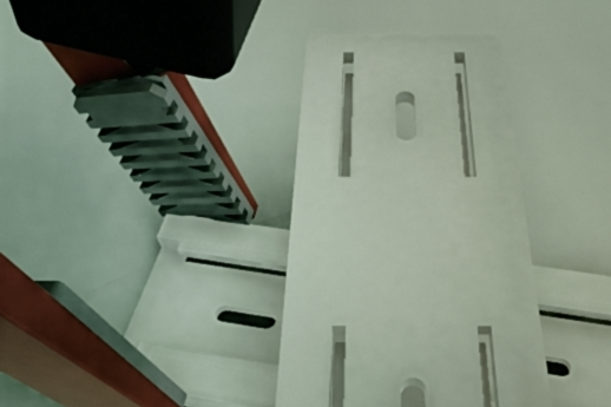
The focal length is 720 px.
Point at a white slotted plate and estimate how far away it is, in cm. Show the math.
Location: (409, 230)
Edges: (283, 317), (539, 317)
Size in pixels = 539 - 283 = 256 px
Physical size ≈ 4.1 cm
Depth = focal length · physical size / size in pixels = 720 · 4.1 / 256 = 11.5 cm
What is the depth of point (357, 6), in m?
0.216
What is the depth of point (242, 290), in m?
0.154
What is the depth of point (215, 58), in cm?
7.6
